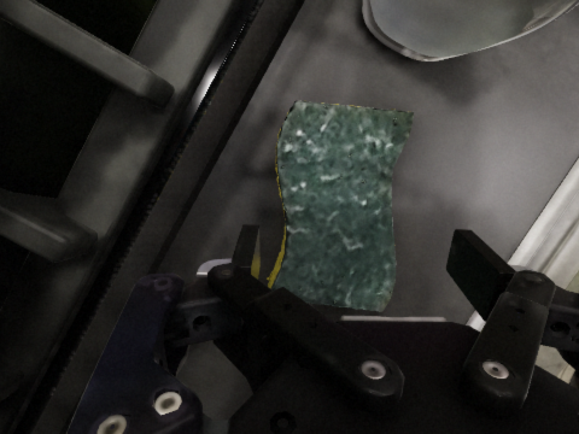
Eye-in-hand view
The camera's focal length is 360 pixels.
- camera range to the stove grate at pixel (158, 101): 11.5 centimeters
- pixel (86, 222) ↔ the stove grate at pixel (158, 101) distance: 4.9 centimeters
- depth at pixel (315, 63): 20.6 centimeters
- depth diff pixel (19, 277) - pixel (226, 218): -9.0 centimeters
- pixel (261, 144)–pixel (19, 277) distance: 13.0 centimeters
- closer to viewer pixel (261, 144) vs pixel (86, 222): Pixel (86, 222)
